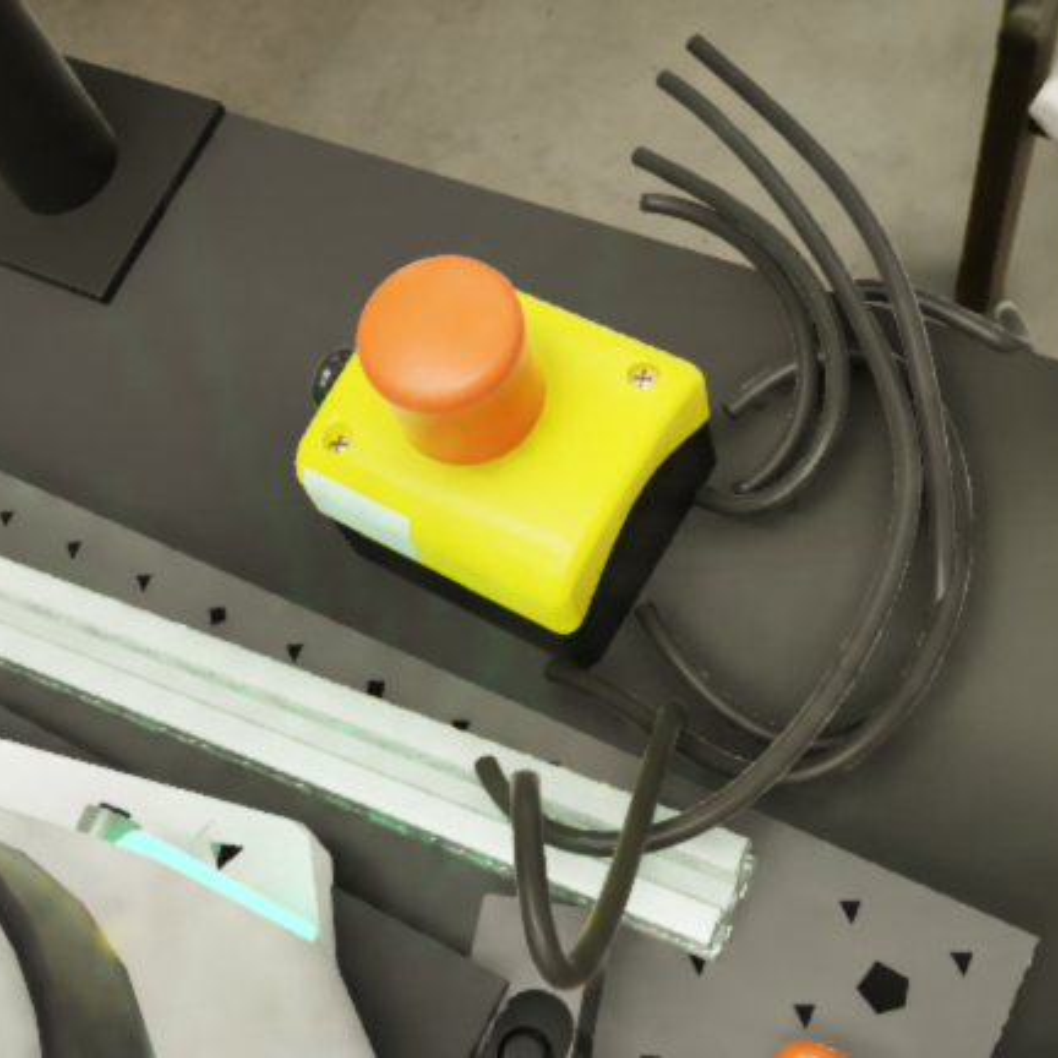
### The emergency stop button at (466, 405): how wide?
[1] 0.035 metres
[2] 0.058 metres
1

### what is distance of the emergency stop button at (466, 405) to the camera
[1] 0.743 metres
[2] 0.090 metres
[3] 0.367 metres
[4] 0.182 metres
3

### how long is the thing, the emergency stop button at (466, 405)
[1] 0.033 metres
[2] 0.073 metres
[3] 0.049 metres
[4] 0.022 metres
3

